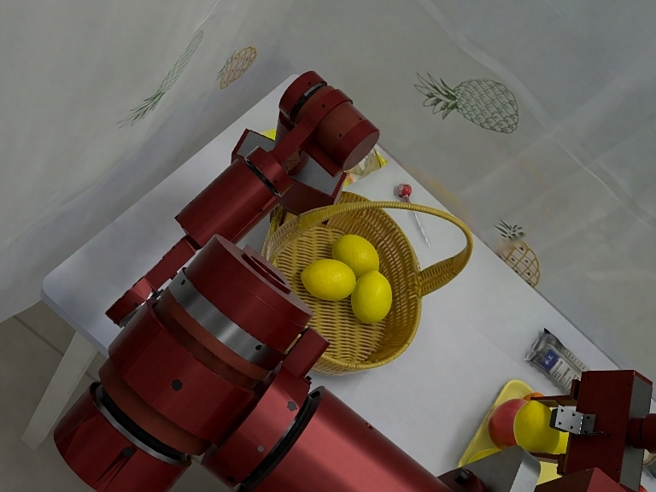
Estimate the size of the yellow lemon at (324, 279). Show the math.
Actual span ≈ 7.8 cm
Opposite edges: (301, 279), (356, 279)
Apparent span = 356 - 301 = 55 px
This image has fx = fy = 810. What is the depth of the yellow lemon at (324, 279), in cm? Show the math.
Distance = focal length × actual span / apparent span = 810 × 7.8 / 55 = 114.9 cm
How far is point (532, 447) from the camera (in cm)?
105.3
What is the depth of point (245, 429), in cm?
49.2
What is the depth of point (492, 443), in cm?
120.3
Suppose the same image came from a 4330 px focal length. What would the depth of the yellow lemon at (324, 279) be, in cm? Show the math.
Distance = focal length × actual span / apparent span = 4330 × 7.8 / 55 = 614.1 cm
